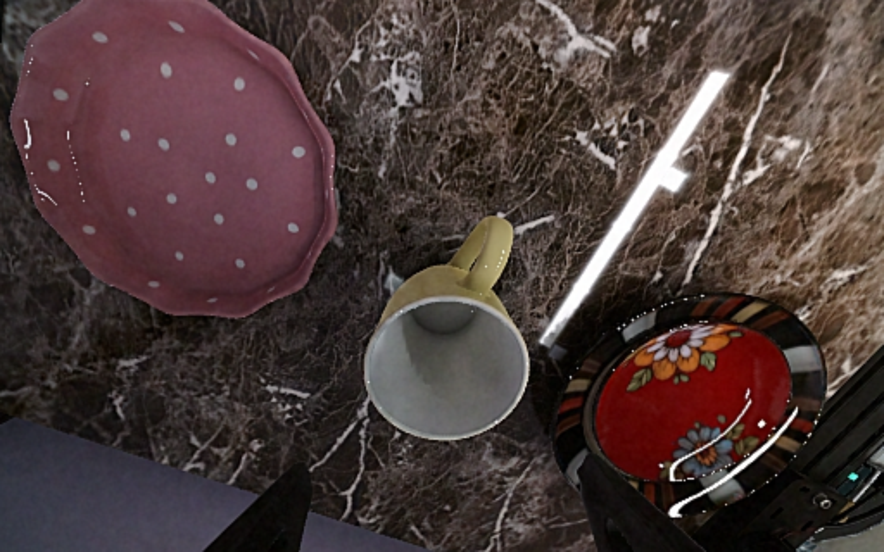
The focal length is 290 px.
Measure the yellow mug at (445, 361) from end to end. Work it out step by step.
True span: about 9.5 cm
Endpoints: (433, 265), (455, 439)
Apparent span = sqrt((455 - 433)^2 + (439 - 265)^2) = 175 px
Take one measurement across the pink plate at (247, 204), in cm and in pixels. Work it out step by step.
True span: about 19.4 cm
Endpoints: (22, 158), (334, 158)
Apparent span = 334 - 22 = 312 px
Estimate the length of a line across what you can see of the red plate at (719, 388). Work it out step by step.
True span: about 16.0 cm
Endpoints: (594, 438), (786, 361)
Apparent span = sqrt((786 - 594)^2 + (438 - 361)^2) = 207 px
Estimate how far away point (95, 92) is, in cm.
18.9
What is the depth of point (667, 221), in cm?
22.5
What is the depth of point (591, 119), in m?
0.205
